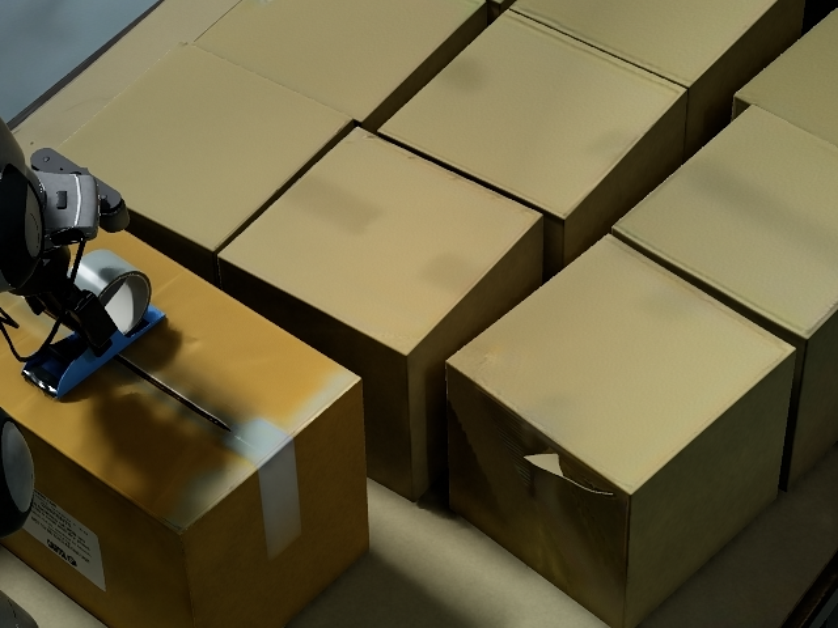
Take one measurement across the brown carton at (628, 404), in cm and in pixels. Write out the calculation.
Actual size ≈ 35.2 cm
Edges: (516, 557), (710, 295)
Size in pixels = √((710 − 516)² + (557 − 295)²) = 326 px
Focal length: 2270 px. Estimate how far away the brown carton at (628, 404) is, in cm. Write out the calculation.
Distance from the camera = focal length × actual size / size in pixels = 2270 × 35.2 / 326 = 245.1 cm
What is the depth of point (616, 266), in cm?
242.6
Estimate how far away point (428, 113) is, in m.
2.60
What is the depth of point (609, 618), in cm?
239.1
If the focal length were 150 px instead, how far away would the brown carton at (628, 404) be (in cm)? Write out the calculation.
Distance from the camera = focal length × actual size / size in pixels = 150 × 35.2 / 326 = 16.2 cm
